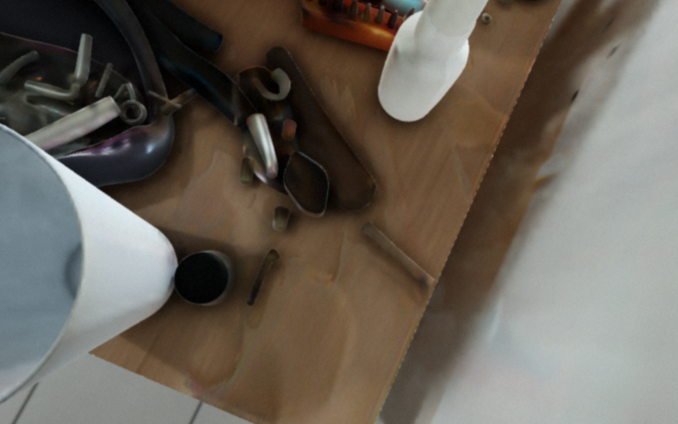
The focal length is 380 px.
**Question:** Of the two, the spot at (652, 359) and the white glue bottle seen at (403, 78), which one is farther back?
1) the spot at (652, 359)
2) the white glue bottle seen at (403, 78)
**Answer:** 2

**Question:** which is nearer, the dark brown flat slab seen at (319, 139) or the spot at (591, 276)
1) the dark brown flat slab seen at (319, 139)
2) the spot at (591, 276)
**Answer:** 2

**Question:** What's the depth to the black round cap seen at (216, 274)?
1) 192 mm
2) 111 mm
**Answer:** 1

